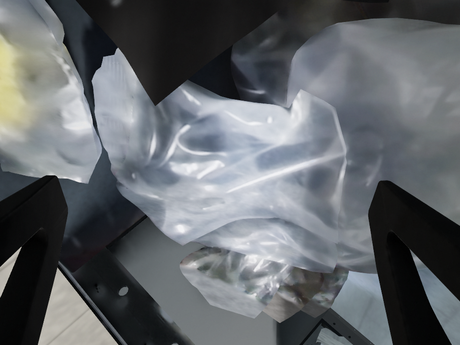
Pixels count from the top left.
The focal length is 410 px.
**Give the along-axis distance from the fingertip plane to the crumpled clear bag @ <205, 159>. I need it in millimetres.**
About 96 mm along the axis.

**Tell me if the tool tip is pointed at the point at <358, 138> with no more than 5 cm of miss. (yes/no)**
No.

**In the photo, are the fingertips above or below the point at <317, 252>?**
In the photo, the fingertips are above the point at <317, 252>.

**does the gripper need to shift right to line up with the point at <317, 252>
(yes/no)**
Yes.

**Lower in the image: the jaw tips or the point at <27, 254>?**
In the image, the point at <27, 254> appears lower than the jaw tips.

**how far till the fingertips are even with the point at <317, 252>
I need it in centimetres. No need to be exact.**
Roughly 14 cm.

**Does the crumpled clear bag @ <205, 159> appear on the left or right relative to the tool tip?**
Left.

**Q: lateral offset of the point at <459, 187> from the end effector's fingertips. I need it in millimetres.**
Estimate: 153 mm to the right.

